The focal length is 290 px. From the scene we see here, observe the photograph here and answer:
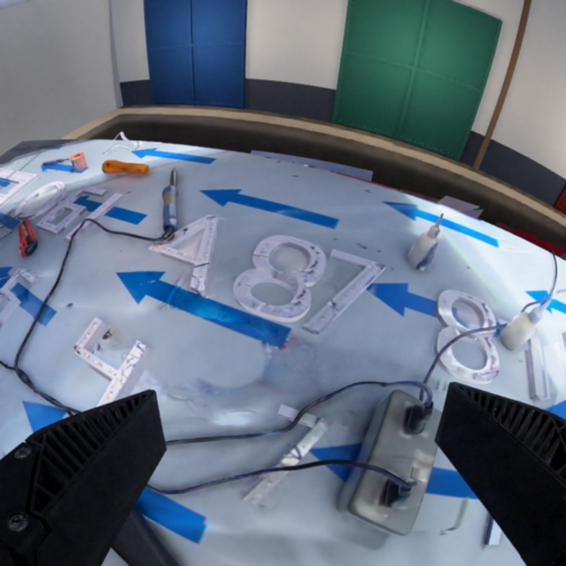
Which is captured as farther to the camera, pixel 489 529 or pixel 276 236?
pixel 276 236

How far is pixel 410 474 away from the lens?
20.6cm

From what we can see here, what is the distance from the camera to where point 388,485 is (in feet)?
0.658

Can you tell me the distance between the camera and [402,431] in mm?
233

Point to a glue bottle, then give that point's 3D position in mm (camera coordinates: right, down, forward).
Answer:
[523, 332], at (335, 68, 307)

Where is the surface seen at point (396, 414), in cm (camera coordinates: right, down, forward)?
(10.8, 12.4, 24.3)

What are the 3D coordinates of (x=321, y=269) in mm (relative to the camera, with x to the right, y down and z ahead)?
(54, -19, 408)

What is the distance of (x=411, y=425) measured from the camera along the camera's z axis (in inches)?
8.79

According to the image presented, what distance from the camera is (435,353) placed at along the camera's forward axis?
1.099 feet

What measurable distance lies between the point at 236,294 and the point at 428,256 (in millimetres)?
289

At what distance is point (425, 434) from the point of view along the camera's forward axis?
230 mm

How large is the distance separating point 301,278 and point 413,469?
0.271 meters

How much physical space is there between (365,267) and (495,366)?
0.239m

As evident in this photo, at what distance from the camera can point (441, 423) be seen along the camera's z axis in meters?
0.090

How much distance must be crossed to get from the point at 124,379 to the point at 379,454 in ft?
0.899

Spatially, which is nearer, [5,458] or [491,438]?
[5,458]

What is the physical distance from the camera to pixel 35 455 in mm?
44

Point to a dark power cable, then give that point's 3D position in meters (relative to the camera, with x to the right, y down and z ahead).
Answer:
[391, 385], at (0.099, 0.093, 0.244)

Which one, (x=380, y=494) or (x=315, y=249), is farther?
(x=315, y=249)
